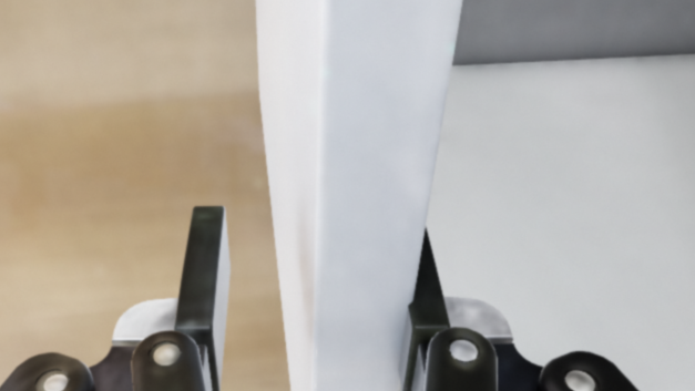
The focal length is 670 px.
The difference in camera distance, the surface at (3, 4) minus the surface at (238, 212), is -143 millimeters.
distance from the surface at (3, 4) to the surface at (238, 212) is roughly 239 millimeters
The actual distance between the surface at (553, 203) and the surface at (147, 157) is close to 336 millimeters.
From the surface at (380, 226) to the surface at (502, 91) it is 255 millimeters.
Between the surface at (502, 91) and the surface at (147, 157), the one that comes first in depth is the surface at (502, 91).
